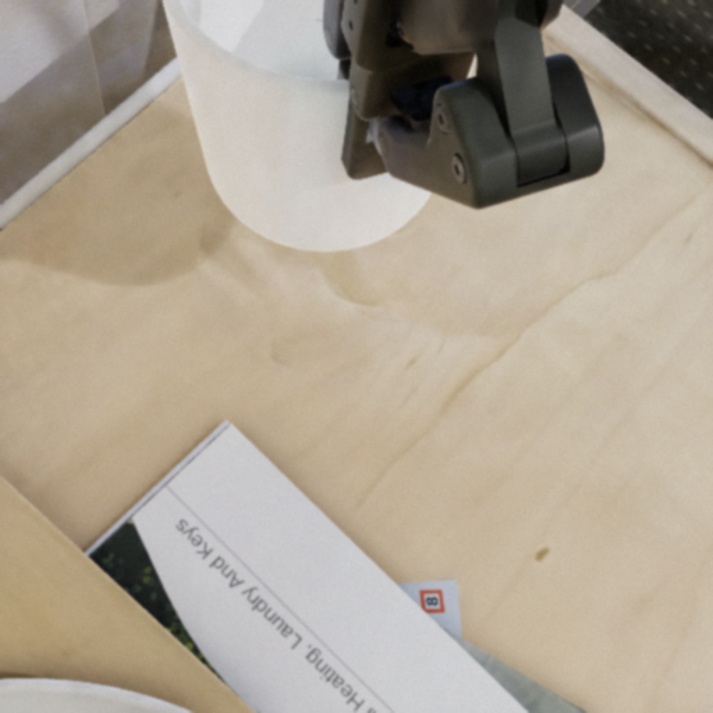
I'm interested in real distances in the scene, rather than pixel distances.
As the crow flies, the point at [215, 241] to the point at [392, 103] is 20.1 centimetres.
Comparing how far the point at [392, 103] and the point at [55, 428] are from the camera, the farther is the point at [55, 428].
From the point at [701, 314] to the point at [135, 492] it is 24.5 centimetres.
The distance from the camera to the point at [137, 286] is 41.9 centimetres.
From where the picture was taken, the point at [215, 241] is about 43.0 centimetres away.
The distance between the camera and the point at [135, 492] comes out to 39.1 centimetres.
